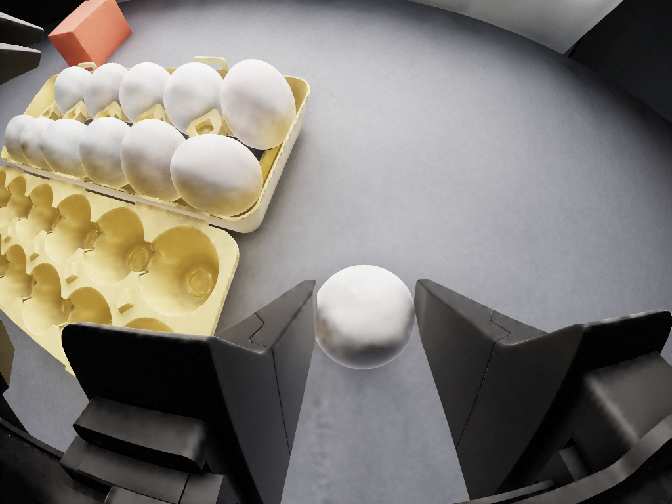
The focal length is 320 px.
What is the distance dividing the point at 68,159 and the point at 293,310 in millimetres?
191

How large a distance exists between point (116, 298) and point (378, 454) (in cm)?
14.5

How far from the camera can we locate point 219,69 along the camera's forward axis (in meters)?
0.166

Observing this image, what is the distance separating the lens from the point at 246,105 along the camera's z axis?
14.2 cm

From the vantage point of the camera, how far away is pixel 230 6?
245 mm

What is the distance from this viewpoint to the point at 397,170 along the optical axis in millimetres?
182

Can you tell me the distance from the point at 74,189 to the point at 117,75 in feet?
0.269

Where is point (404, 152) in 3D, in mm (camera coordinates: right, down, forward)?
(42, -61, 186)

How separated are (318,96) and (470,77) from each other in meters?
0.122

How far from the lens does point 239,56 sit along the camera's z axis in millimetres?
217

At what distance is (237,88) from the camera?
13.7 centimetres

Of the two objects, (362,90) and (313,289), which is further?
(362,90)

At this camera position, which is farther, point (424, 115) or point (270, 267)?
point (424, 115)

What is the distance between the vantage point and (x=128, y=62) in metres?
0.225

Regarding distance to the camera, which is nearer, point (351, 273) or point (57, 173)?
point (351, 273)

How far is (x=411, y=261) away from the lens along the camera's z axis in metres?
0.166

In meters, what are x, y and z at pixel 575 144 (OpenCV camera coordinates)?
(0.190, -0.085, 0.194)
